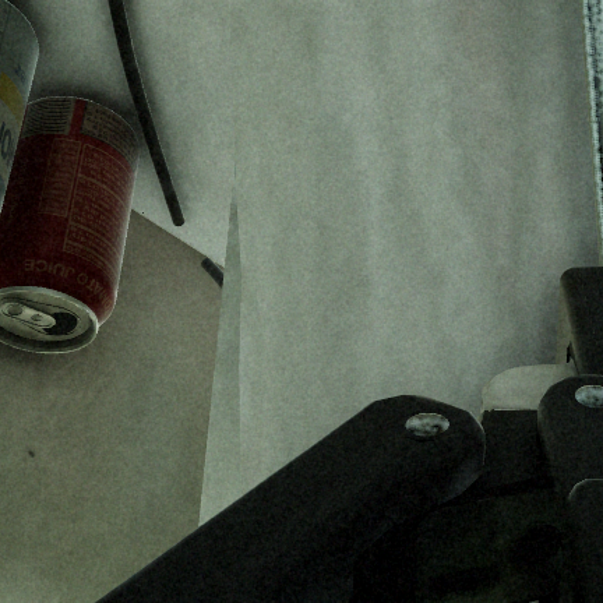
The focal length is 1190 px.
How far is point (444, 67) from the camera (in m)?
0.200
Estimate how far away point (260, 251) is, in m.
0.210
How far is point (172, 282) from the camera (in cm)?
70.1
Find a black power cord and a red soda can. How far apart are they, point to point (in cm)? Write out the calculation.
Black power cord: at (120, 24), depth ~ 55.7 cm
Red soda can: at (59, 168), depth ~ 57.1 cm
Offset in the image plane ~ 7.4 cm
Depth offset = 57.1 - 55.7 = 1.4 cm
Straight-line distance = sqrt(offset in the image plane**2 + depth offset**2) = sqrt(7.4**2 + 1.4**2) = 7.5 cm
